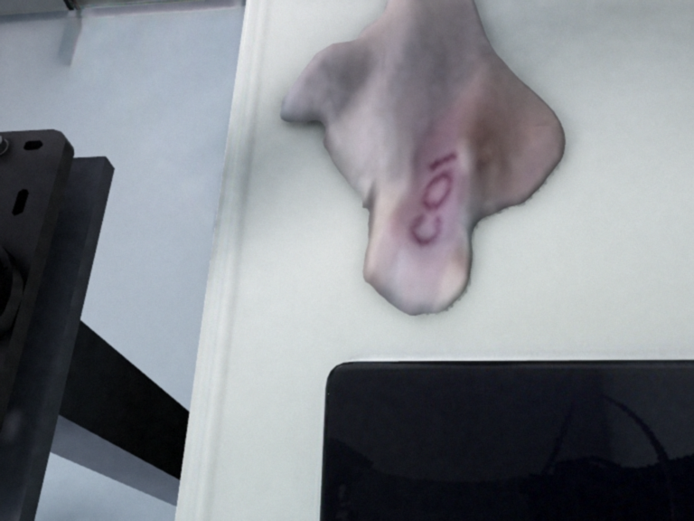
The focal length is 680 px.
(1) Find the distance between the crumpled cloth @ (402,118) and the camera. Use cm.
Solution: 36.1 centimetres.
(2) What is the true 3D distance from the crumpled cloth @ (402,118) to the spot at (447,81) in cm?
Solution: 3.8 centimetres.
(3) The spot at (161,123) is it farther from camera than the spot at (602,213)?
Solution: Yes.
(4) If I'm looking through this camera, how far away is the spot at (520,257) in cm?
Solution: 34.0 centimetres.
(5) Which is farther away in this picture, the spot at (63,46) or the spot at (582,251)?
Solution: The spot at (63,46).
